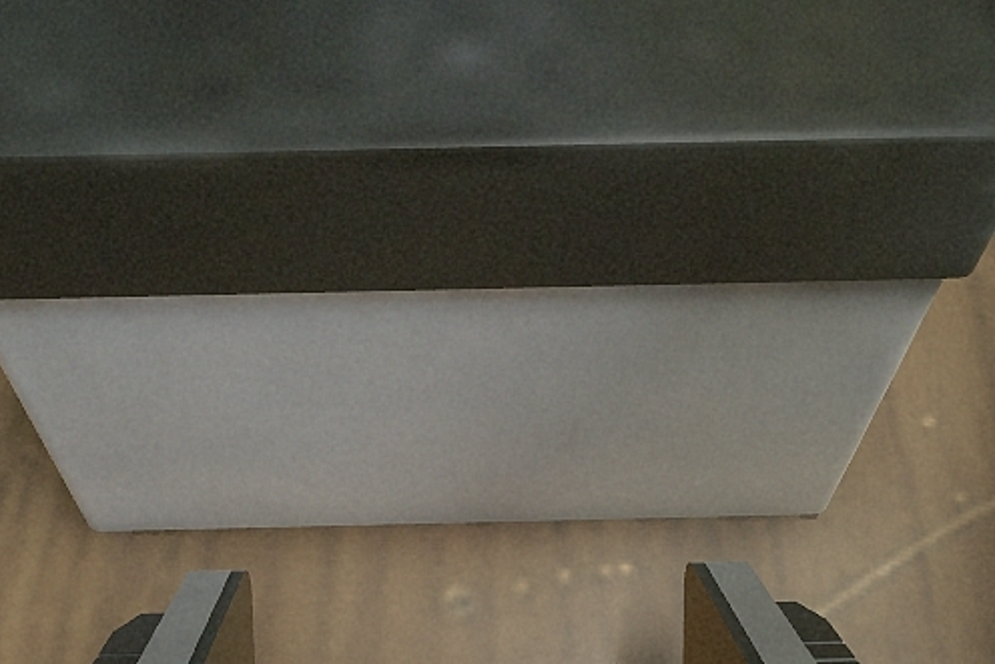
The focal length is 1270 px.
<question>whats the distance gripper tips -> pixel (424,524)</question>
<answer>3.9 cm</answer>
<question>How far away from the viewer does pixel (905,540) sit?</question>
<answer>18.5 cm</answer>
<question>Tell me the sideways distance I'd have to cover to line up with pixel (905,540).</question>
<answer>right by 6.4 cm</answer>
